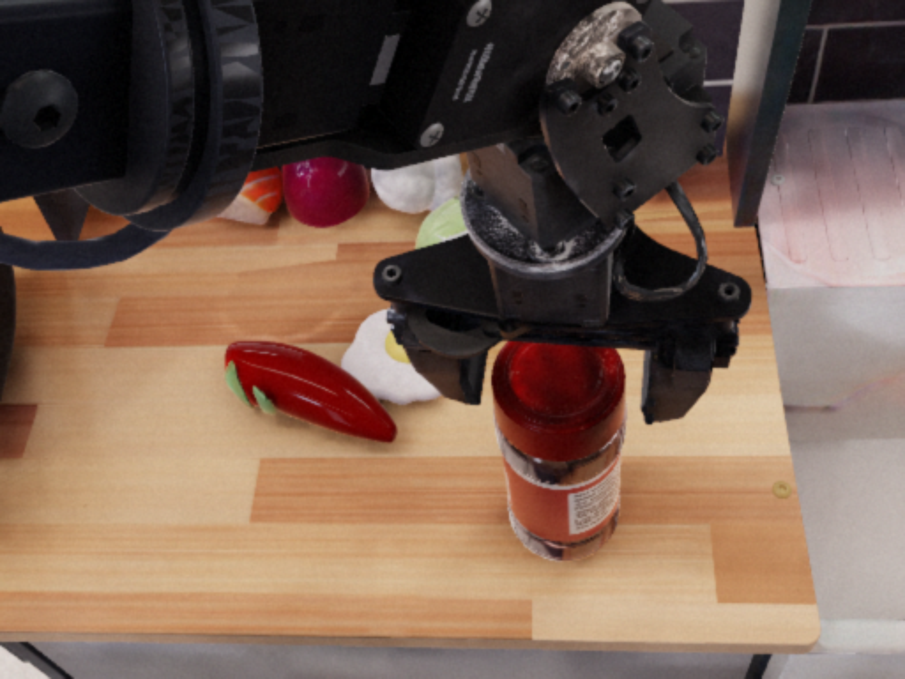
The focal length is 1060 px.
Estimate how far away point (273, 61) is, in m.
0.14
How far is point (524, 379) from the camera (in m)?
0.34
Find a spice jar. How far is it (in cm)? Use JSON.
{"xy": [539, 513], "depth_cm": 37.8}
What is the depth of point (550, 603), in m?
0.40
